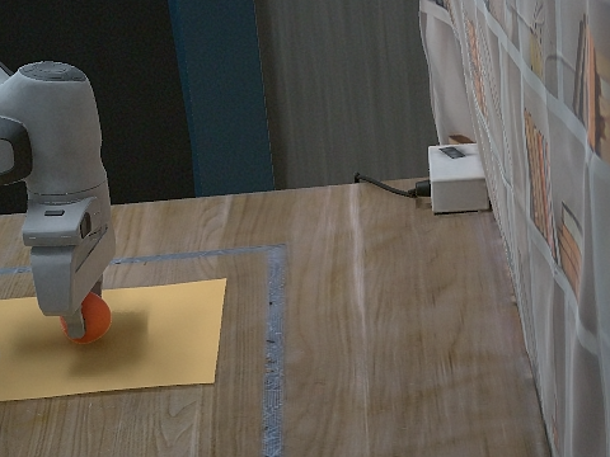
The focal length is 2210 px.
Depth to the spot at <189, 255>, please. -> Roughly 8.9 ft
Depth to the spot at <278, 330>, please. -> Roughly 8.0 ft
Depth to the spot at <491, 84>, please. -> Roughly 7.5 ft
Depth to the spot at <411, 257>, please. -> Roughly 8.6 ft
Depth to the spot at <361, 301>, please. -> Roughly 8.2 ft
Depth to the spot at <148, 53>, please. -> Roughly 13.3 ft
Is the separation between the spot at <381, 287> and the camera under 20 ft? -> Yes
